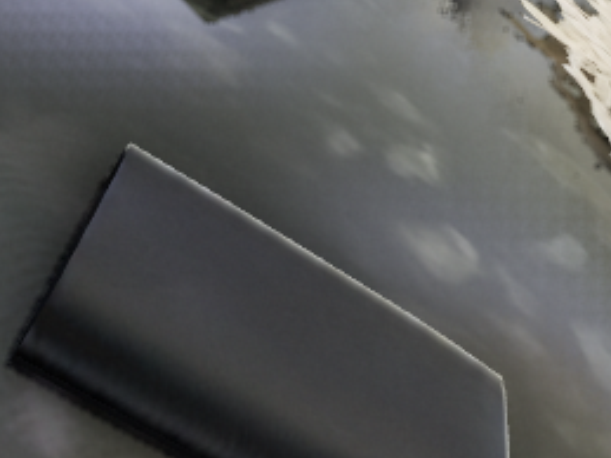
Question: Hey, which is nearer the camera, the spot at (520, 81) or the black flat slab at pixel (142, 315)?
Answer: the black flat slab at pixel (142, 315)

Question: Give me the direct distance from the black flat slab at pixel (142, 315) to the spot at (373, 430).
Answer: around 3.5 cm

Question: Estimate the camera's range to the spot at (522, 312).
Answer: around 17.3 cm

Question: depth of the spot at (541, 64)
Answer: around 25.4 cm

Question: Quick one: depth of the spot at (175, 279)?
Answer: around 11.6 cm

Question: Tell me the distance from the viewpoint to the spot at (380, 171).
Answer: around 17.4 cm

